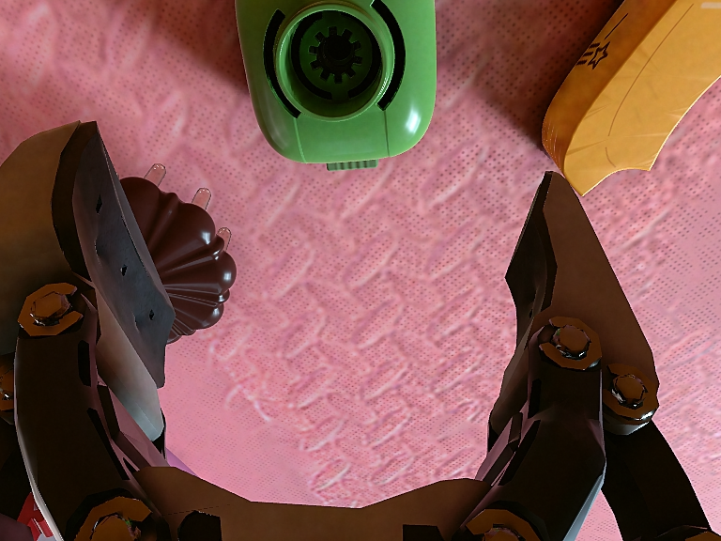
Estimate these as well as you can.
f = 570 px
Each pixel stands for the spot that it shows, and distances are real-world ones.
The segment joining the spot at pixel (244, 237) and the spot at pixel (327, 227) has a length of 3.1 centimeters.
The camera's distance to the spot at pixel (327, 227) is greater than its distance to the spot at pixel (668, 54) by 5.6 centimeters.
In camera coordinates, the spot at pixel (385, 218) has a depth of 20.8 centimeters.
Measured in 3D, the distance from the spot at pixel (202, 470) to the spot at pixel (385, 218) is 17.4 centimeters.
